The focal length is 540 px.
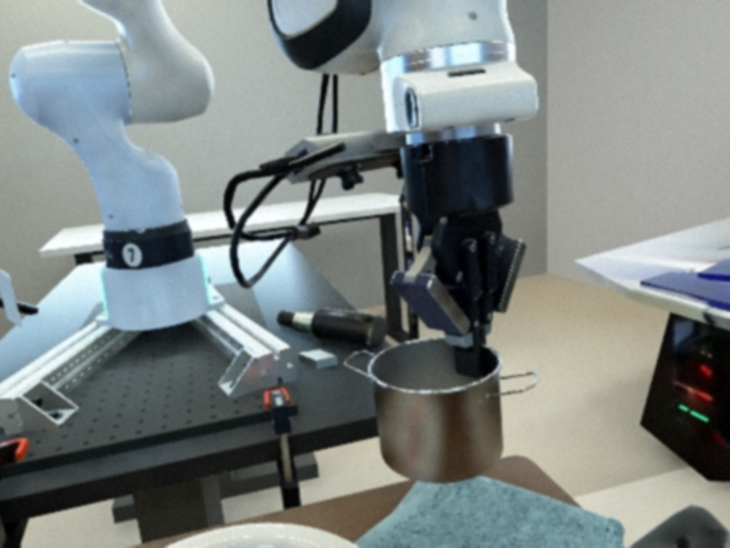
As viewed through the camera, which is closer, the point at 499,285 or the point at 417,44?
the point at 417,44

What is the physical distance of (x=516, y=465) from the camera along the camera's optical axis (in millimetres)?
536

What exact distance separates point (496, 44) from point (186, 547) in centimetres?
37.4

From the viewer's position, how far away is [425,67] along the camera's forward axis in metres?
0.327

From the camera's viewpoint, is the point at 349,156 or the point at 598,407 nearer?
the point at 349,156

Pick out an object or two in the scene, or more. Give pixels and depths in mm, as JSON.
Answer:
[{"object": "steel pot", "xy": [432, 430], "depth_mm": 345}]

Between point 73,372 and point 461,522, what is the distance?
20.81 inches

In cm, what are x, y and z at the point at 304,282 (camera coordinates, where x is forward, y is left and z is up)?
(115.7, 12.8, -1.8)

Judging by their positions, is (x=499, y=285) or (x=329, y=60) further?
(x=499, y=285)

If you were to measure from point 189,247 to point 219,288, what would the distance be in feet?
1.089

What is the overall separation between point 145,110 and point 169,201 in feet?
0.409

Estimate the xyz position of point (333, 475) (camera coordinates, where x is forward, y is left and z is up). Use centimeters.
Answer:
(171.0, 9.8, -63.4)

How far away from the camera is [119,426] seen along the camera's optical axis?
58.1 centimetres

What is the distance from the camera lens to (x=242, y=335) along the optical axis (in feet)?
2.307

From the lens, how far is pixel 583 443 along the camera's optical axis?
1783 millimetres

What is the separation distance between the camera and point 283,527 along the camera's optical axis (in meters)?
0.369

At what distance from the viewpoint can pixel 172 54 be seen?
71.6 cm

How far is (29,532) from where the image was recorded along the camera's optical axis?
1549 millimetres
